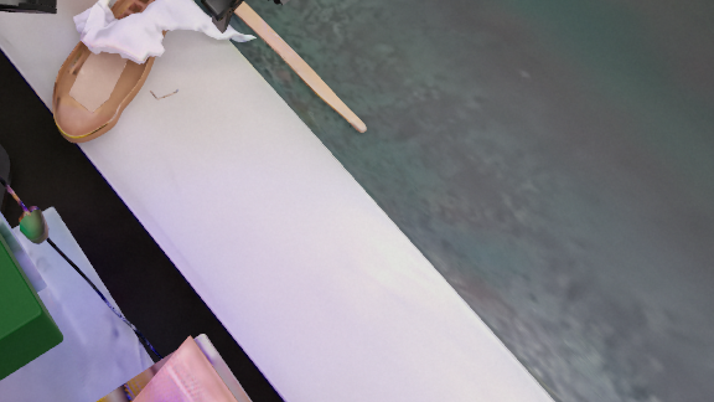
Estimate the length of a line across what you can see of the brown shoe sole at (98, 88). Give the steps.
Physical span ≈ 10.0 cm
Edges: (62, 65), (126, 107)
Apparent span = √((126 − 62)² + (107 − 65)²) = 77 px
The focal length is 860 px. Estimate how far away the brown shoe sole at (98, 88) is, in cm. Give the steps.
Distance from the camera = focal length × physical span ÷ apparent span = 860 × 10.0 ÷ 77 = 111.7 cm
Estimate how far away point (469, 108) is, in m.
1.205
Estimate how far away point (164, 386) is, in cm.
88.3
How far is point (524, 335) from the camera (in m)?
1.081
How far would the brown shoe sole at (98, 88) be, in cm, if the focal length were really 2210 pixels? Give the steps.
Distance from the camera = focal length × physical span ÷ apparent span = 2210 × 10.0 ÷ 77 = 287.0 cm
